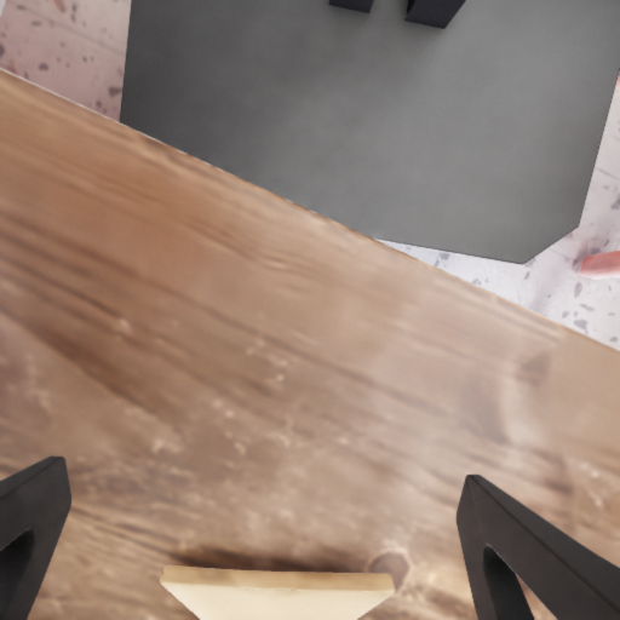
Distance of the spot at (285, 606) from the lens in cm? Roughly is fine. Format: JSON
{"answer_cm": 13}
In the tool frame, what is the left/right and up/down move toward the spot at (293, 583) in cm? Roughly is fine. Format: JSON Count right and down as positive.
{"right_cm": 0, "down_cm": 4}
Before grasping, in my camera's picture, do I need to go up or down to point straight at the spot at (269, 607)? Format: JSON
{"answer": "down"}
Is the robot's tool lined up with the spot at (285, 606), allowing 3.5 cm of error? Format: JSON
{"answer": false}
